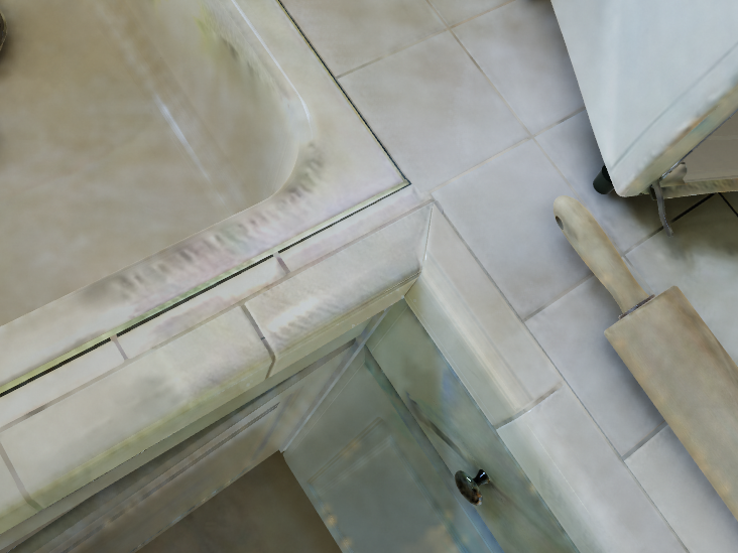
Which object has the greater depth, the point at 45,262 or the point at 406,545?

the point at 406,545

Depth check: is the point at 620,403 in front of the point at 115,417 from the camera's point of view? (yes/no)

no

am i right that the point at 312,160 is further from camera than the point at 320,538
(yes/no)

no

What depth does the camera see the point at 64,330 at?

476 mm

